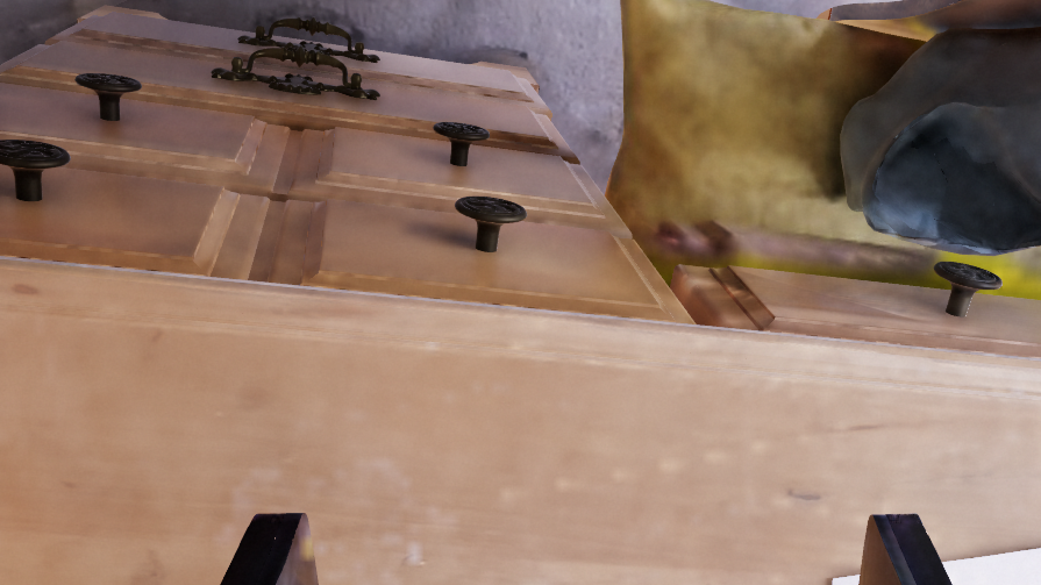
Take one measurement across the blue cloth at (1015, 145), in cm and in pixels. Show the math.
Physical span ≈ 10.9 cm
Opposite edges: (1015, 29), (1015, 251)
Span in the image = 251 − 29 = 222 px
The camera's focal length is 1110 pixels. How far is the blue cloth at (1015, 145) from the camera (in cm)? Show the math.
Distance = focal length × physical span ÷ span in the image = 1110 × 10.9 ÷ 222 = 54.5 cm
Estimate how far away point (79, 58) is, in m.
0.702
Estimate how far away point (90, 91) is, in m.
0.653
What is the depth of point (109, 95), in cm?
57.2
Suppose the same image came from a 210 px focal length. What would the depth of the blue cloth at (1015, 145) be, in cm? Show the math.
Distance = focal length × physical span ÷ span in the image = 210 × 10.9 ÷ 222 = 10.3 cm
